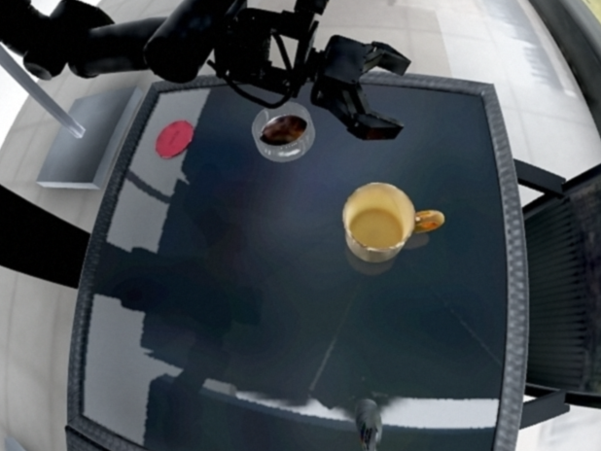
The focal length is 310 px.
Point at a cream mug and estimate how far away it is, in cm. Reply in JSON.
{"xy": [381, 215], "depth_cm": 46.9}
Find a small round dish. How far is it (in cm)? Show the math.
Pixel: (269, 129)
Edges: (255, 141), (311, 123)
Size in pixels = sqrt((311 - 255)^2 + (141 - 123)^2) = 59 px
True size: about 9.9 cm
Distance = focal length * true size / size in pixels = 310 * 9.9 / 59 = 52.0 cm
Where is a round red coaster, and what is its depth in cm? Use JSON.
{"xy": [172, 139], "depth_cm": 56.7}
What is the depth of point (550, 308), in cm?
54.4
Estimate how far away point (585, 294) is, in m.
0.455
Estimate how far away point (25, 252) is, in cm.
41.4
